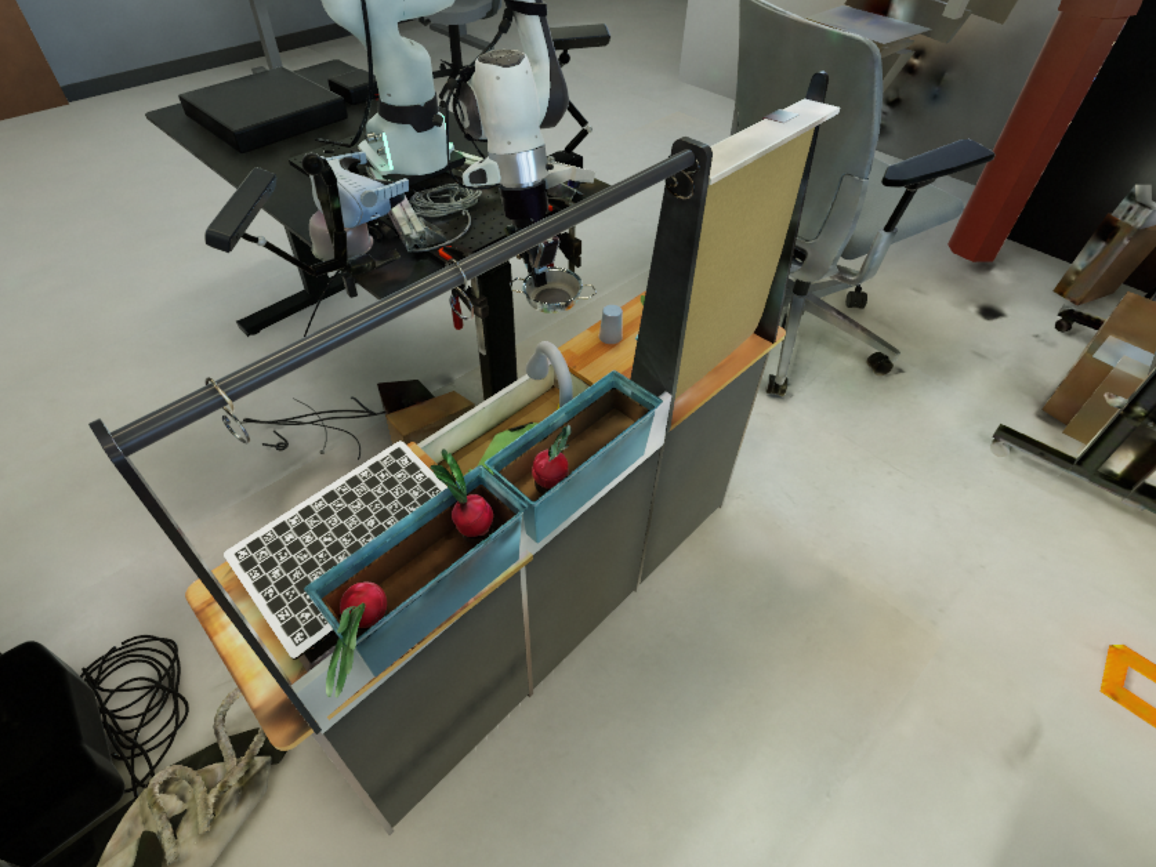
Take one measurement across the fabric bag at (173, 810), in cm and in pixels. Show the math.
Actual size ≈ 18.4 cm
Endpoints: (145, 789), (223, 847)
Size in the image = √((223 - 145)² + (847 - 789)²) = 97 px
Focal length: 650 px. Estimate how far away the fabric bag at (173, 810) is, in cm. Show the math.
Distance = focal length · actual size / size in the image = 650 · 18.4 / 97 = 123.3 cm
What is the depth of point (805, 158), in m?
1.054
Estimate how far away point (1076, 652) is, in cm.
142.8
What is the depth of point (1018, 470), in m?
1.789
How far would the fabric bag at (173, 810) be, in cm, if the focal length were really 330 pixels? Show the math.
Distance = focal length · actual size / size in the image = 330 · 18.4 / 97 = 62.6 cm
